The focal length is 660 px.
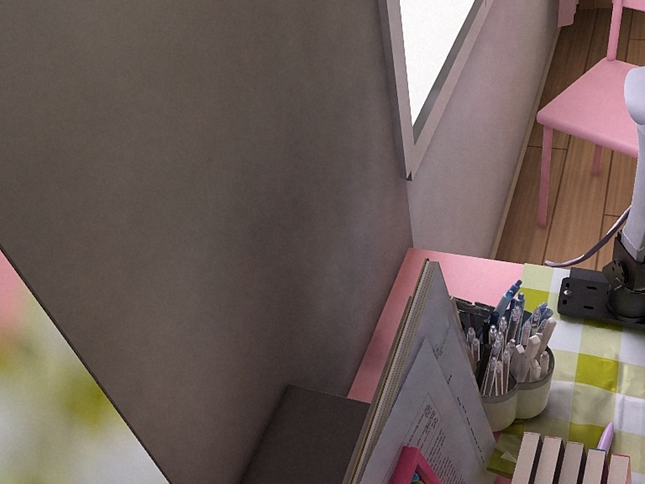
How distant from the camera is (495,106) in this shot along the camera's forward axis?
1.771 metres

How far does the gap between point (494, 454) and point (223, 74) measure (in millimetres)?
548

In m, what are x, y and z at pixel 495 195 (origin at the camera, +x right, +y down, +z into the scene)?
(0.533, -0.143, 2.005)

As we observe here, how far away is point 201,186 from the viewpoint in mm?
545

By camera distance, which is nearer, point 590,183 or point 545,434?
point 545,434

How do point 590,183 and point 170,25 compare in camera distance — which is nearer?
point 170,25

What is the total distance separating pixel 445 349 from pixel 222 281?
0.251m

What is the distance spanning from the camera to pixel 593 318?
958 millimetres

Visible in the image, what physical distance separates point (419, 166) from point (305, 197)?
0.465 meters

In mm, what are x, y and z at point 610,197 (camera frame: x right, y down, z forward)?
(986, -154, 2210)

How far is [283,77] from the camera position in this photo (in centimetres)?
64.8

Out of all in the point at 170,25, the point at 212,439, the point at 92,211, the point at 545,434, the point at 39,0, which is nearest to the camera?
the point at 39,0

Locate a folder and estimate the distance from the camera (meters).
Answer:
[350,472], 0.583 meters

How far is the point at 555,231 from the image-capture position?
2.141m

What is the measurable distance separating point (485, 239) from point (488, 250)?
0.343ft

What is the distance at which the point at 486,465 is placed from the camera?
79.6 centimetres

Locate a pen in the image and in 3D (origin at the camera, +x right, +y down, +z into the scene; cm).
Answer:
(526,362), at (24.5, 14.5, 78.5)

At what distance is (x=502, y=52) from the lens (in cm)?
176.3

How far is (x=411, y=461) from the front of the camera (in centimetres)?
59.0
